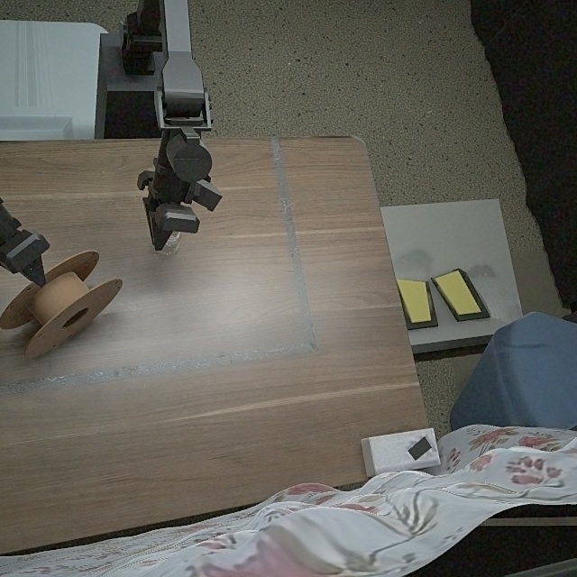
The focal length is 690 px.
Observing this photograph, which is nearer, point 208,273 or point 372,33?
point 208,273

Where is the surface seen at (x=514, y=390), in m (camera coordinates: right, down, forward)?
(0.646, 0.293, 1.987)

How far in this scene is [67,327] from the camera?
1.177 metres

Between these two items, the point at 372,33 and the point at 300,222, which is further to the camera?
the point at 372,33

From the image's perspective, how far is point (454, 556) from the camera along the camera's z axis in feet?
3.134

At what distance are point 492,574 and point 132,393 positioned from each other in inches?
27.98

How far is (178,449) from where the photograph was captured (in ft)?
4.078

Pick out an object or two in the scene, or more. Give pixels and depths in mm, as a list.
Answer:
- white power socket box (422, 441): 1330 mm
- brown cardboard reel (53, 306): 1118 mm

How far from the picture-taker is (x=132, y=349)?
1.276m

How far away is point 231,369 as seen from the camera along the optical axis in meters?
1.317

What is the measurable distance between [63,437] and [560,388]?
56.28 inches

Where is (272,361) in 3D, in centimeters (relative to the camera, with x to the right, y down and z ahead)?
(-3.1, 14.2, 134.5)

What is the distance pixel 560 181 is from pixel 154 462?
1936 mm

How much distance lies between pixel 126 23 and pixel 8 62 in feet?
2.436

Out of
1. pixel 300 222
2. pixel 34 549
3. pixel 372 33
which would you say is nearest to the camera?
pixel 300 222

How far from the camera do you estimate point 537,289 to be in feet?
8.669

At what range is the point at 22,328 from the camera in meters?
1.232

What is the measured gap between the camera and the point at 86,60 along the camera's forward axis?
6.482 feet
